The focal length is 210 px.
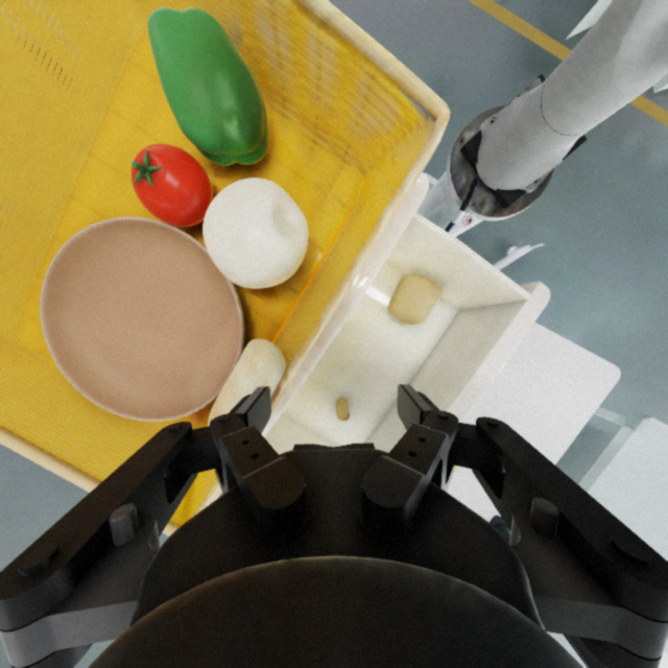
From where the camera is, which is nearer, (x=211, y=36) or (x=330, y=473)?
(x=330, y=473)

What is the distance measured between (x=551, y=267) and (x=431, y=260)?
1.486 meters

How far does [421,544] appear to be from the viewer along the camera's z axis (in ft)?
0.158

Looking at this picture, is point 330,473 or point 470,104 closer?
point 330,473

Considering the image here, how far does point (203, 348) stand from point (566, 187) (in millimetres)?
1893

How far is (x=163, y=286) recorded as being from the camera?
0.223m

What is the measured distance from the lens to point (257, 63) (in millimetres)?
184

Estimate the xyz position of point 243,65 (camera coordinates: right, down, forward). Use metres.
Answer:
(-0.066, -0.197, 0.157)

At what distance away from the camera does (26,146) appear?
0.624 ft

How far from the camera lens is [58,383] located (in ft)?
0.767

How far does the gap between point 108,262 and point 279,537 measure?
301mm

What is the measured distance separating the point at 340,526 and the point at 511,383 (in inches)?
27.56

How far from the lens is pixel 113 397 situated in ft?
0.745

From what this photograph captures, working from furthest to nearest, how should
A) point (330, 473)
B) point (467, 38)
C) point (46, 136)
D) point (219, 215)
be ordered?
point (467, 38)
point (46, 136)
point (219, 215)
point (330, 473)

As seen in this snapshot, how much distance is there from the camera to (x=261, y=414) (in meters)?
0.126

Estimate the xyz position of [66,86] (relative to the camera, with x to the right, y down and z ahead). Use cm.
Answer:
(-23.5, -21.8, 18.9)

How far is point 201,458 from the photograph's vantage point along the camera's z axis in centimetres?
9.2
